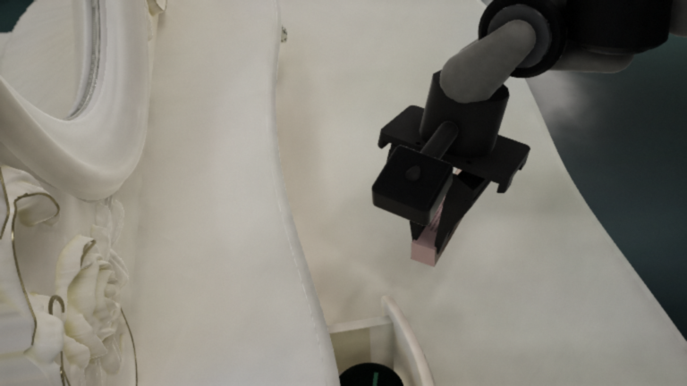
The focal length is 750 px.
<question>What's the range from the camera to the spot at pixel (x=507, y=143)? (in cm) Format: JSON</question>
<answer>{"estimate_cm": 57.6}</answer>
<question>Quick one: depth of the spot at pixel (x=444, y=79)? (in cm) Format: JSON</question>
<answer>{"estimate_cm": 52.4}</answer>
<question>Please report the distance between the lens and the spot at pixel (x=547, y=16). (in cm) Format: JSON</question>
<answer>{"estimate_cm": 47.6}</answer>
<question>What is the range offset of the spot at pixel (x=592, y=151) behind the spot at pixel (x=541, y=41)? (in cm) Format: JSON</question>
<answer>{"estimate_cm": 145.9}</answer>
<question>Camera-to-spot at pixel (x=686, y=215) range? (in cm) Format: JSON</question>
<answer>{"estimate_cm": 174.2}</answer>
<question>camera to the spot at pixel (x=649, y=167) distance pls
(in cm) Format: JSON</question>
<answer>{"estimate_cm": 187.5}</answer>
